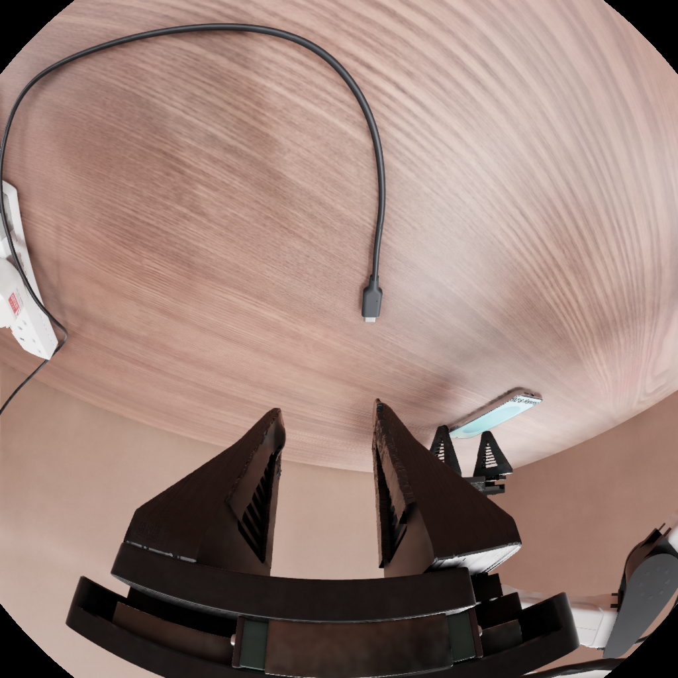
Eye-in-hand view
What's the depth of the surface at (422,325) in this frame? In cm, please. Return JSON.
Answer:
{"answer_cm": 21.1}
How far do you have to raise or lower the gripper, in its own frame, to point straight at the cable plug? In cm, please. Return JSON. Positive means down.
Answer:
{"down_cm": -1.5}
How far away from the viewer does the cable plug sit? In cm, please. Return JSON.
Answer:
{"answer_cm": 18.3}
